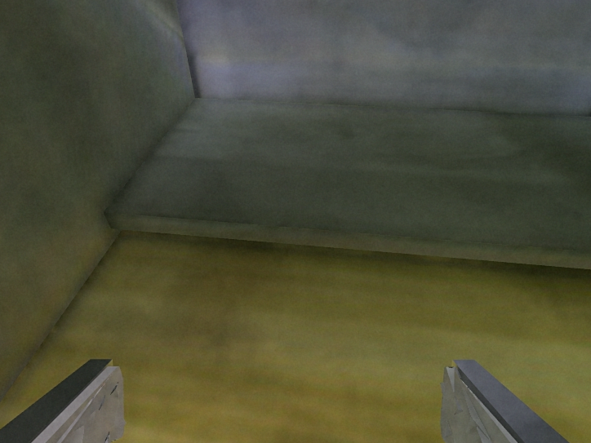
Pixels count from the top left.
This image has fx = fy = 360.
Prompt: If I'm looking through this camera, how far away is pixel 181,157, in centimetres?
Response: 22.3 centimeters

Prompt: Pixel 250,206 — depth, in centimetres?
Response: 18.7 centimeters

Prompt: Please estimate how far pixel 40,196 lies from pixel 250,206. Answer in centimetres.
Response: 9.0 centimeters

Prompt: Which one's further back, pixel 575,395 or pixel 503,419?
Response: Pixel 575,395

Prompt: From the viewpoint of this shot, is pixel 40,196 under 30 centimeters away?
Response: Yes

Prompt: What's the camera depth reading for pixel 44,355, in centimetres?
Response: 14.7 centimeters

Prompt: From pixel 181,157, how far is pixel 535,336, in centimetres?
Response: 20.7 centimeters

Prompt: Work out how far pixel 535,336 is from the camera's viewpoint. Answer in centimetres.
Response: 15.3 centimeters

